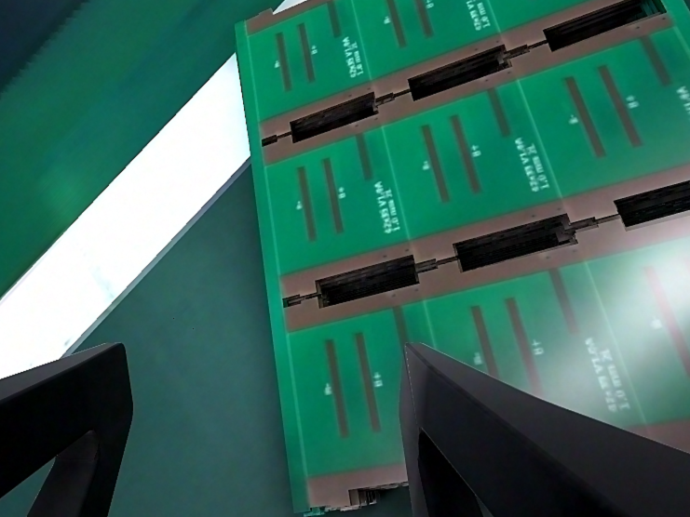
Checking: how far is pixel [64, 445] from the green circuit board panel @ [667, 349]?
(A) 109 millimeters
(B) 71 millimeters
A

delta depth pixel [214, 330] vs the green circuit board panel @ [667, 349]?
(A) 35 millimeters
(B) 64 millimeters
B

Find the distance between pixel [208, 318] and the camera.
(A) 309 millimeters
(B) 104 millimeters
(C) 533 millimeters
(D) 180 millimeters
D

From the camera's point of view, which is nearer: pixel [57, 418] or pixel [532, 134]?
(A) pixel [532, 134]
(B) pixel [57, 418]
B

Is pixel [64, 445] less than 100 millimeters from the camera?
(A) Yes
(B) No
A

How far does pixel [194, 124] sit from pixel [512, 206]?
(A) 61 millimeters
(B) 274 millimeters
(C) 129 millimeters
C

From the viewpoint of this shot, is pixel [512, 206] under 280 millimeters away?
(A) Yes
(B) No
A

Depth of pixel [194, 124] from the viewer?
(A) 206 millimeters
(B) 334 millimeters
A

